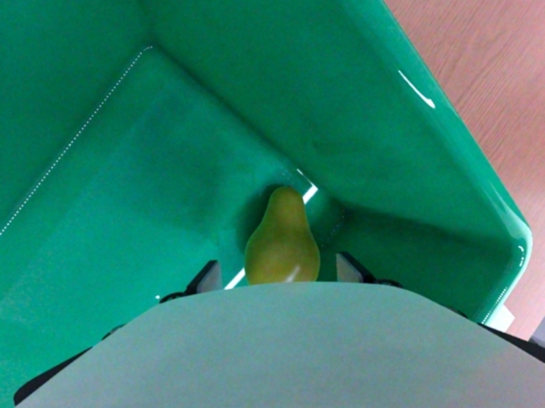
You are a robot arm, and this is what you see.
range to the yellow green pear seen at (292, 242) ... 6 inches.
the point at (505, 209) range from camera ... 4 inches.
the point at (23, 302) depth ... 6 inches.
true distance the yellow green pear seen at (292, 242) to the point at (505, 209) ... 5 inches.
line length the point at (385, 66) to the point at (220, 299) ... 4 inches.
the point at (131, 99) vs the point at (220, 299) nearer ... The point at (220, 299).
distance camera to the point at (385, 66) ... 3 inches.
